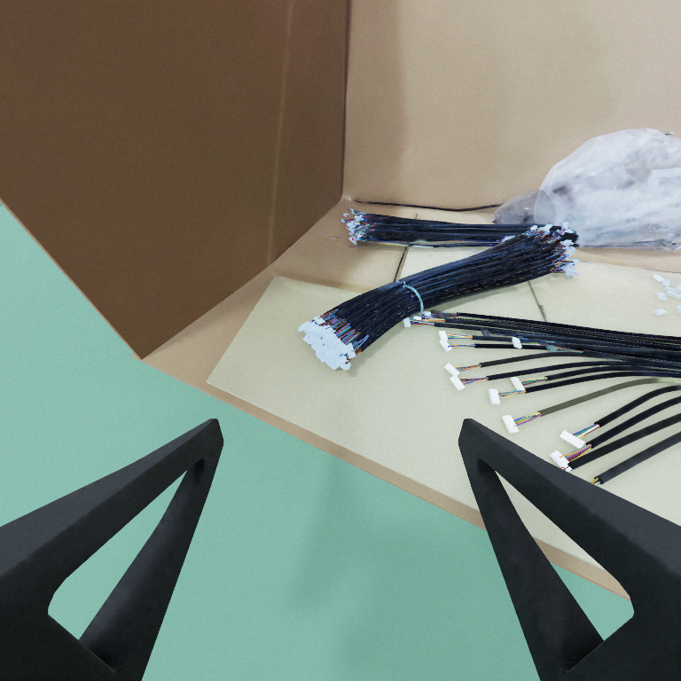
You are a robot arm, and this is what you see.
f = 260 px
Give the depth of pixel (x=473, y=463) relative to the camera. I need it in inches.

3.8

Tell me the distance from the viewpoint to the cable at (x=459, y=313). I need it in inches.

12.0

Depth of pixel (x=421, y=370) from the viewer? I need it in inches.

10.0

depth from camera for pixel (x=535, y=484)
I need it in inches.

2.6

